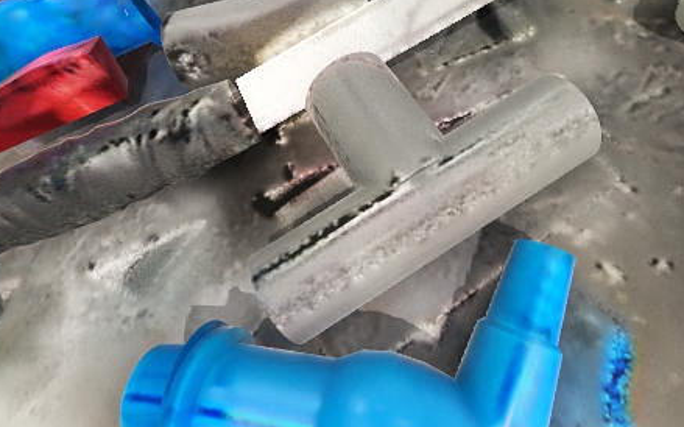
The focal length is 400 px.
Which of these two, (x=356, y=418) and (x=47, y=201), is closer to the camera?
(x=356, y=418)

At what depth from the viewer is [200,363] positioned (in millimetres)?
82

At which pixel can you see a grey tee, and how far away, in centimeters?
[345, 262], 8.5 centimeters

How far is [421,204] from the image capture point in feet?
0.275

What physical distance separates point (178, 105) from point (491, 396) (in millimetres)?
108

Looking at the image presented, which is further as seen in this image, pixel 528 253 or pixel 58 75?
pixel 58 75

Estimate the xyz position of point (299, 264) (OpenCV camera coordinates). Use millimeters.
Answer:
(-8, 10, 86)

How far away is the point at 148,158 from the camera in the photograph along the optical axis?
0.396 ft

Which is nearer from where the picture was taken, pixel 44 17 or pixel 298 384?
pixel 298 384

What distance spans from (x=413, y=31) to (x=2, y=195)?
0.408ft

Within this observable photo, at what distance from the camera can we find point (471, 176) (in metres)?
0.083

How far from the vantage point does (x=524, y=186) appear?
8.5cm

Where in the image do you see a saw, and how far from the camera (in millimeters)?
[120,155], 120 millimeters

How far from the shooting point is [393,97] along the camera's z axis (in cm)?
9.3

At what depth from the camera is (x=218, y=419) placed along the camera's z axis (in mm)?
79

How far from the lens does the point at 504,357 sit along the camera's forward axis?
7.3cm

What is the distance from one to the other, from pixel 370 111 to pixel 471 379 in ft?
0.200

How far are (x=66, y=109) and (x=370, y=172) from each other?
0.346 feet

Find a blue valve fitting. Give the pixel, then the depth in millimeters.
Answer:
[52, 64], 119 millimeters

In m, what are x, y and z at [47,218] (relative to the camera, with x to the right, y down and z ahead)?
(-0.084, 0.001, 0.126)
